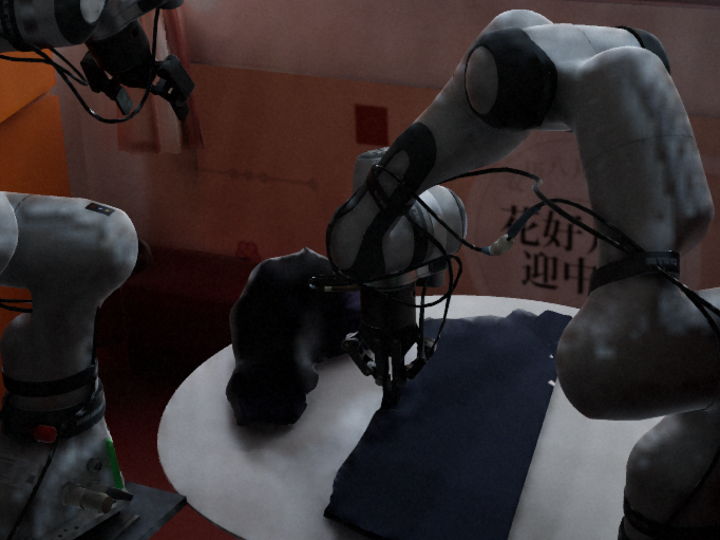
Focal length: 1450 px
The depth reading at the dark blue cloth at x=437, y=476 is 1.84 meters.
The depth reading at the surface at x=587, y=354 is 1.29 meters.
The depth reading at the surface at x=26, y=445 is 1.71 meters.
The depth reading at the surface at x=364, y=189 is 1.73 meters.
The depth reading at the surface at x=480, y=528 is 1.74 meters.
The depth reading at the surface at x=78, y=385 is 1.71 meters.
